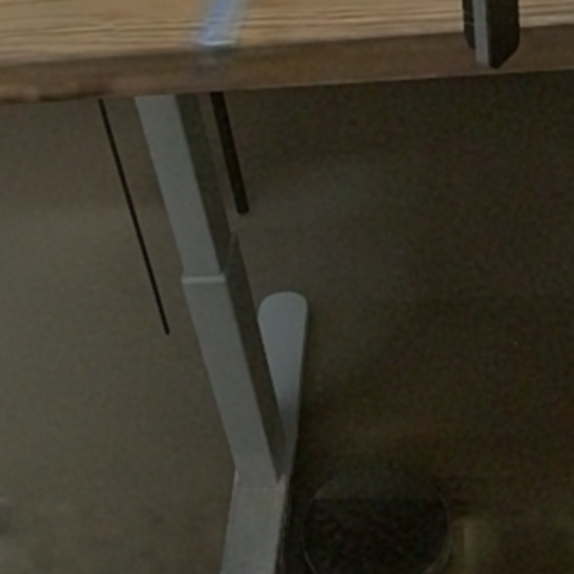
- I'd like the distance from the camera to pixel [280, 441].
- Around 1.33 meters.
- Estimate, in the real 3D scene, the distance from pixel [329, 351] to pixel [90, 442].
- Around 0.36 meters.
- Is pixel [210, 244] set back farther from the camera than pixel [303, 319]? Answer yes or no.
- No.
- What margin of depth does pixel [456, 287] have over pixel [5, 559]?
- Around 0.23 meters.
